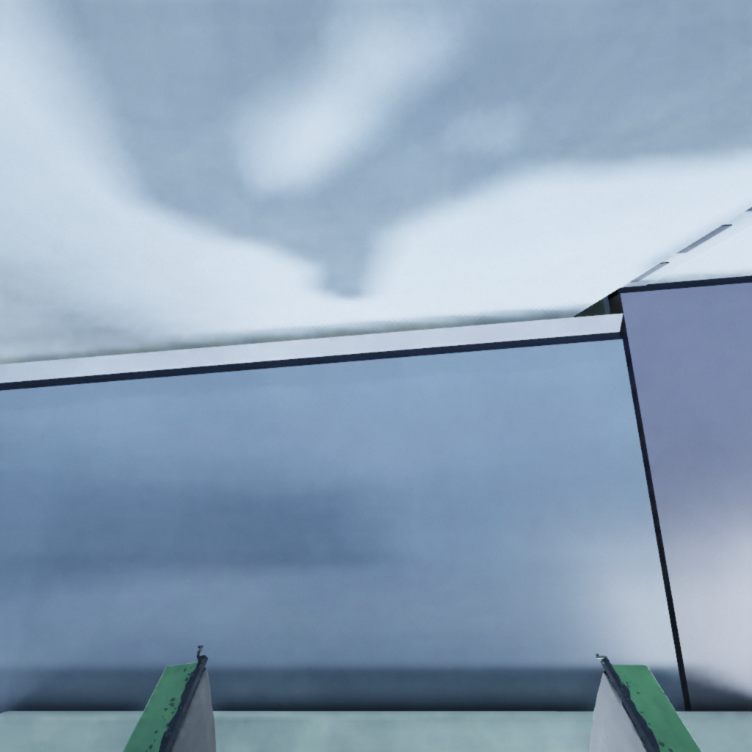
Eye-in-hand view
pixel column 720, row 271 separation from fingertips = 167mm
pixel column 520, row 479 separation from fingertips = 76mm
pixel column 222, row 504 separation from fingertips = 82mm
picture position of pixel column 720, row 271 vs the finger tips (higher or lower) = higher
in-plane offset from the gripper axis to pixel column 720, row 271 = right: 119mm, up: 86mm
